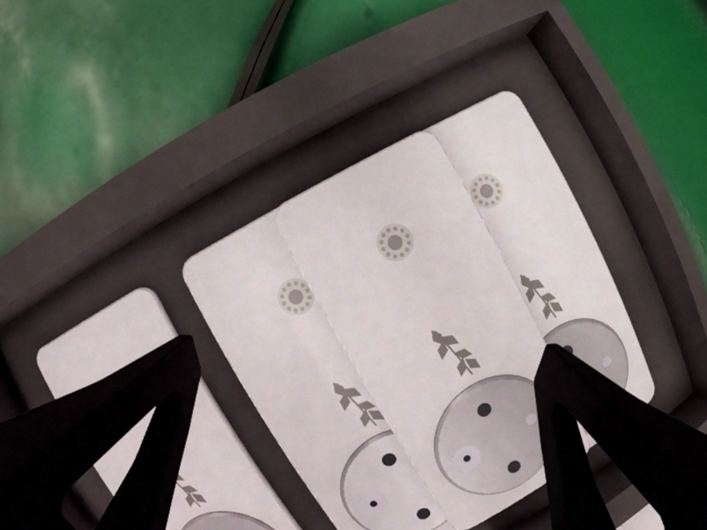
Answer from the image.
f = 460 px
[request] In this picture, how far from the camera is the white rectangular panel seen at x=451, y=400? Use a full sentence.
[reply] Along the camera's viewing axis, the white rectangular panel seen at x=451, y=400 is 17.4 centimetres out.
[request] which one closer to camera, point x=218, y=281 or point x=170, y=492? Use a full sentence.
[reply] In the comparison between point x=218, y=281 and point x=170, y=492, the closer to the camera is point x=170, y=492.
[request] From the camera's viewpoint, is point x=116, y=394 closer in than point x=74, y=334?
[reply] Yes.
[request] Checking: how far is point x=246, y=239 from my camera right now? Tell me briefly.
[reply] The image puts point x=246, y=239 at a depth of 17.4 centimetres.
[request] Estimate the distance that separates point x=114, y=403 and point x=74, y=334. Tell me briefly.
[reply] The straight-line distance between point x=114, y=403 and point x=74, y=334 is 12.3 centimetres.
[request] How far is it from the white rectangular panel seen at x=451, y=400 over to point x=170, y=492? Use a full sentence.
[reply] The white rectangular panel seen at x=451, y=400 and point x=170, y=492 sit about 11.3 centimetres from each other.
